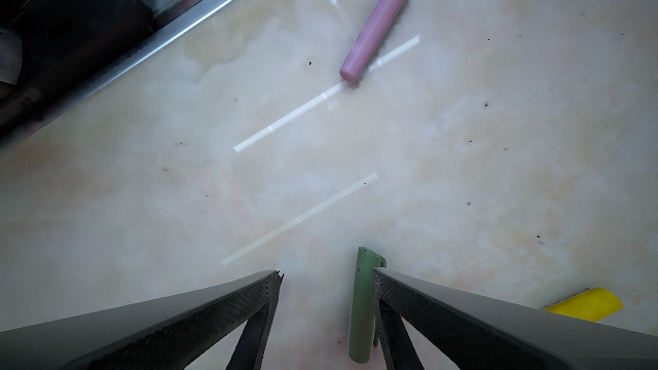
<question>Camera-to-point x=42, y=130 range in mm? Return JSON.</question>
<answer>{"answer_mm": 126}</answer>
<question>Is point x=379, y=30 nearer than 72mm to the camera or not? Return JSON.</question>
<answer>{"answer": false}</answer>
<question>What is the Euclidean distance between the pink pen seen at x=361, y=52 and point x=379, y=30 in mm? Return JSON.</question>
<answer>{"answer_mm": 15}</answer>
<question>is the pink pen seen at x=361, y=52 closer than 250mm to the camera
Return JSON.</question>
<answer>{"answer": true}</answer>
<question>Tell me the distance from the viewpoint to point x=216, y=134. Report lengths in mm. Return JSON.</question>
<answer>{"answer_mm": 120}</answer>
<question>Find the distance between point x=525, y=95 and the camera. Report lengths in mm. Return JSON.</question>
<answer>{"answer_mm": 110}</answer>
<question>Is point x=100, y=71 less than 80mm away from where the picture was taken? Return JSON.</question>
<answer>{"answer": false}</answer>
<question>Tell me the distance from the viewpoint to point x=438, y=190. Report lengths in mm. Return JSON.</question>
<answer>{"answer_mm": 114}</answer>
